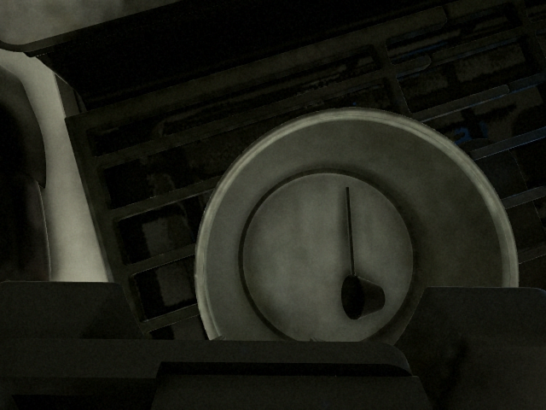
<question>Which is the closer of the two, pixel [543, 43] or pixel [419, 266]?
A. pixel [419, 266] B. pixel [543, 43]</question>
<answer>A.</answer>
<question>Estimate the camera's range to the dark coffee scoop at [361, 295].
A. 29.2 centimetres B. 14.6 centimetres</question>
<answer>A.</answer>
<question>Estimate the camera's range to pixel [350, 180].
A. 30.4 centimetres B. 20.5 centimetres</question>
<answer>A.</answer>
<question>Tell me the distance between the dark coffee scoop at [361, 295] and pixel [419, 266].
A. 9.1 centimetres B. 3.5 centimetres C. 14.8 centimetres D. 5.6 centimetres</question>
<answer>D.</answer>
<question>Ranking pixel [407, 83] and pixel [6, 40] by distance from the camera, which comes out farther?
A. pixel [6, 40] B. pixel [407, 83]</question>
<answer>B.</answer>
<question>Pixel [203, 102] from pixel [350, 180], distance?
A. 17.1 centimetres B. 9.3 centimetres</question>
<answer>A.</answer>
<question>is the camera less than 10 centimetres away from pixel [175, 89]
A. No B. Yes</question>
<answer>A.</answer>
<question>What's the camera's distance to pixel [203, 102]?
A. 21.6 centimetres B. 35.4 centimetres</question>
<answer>B.</answer>
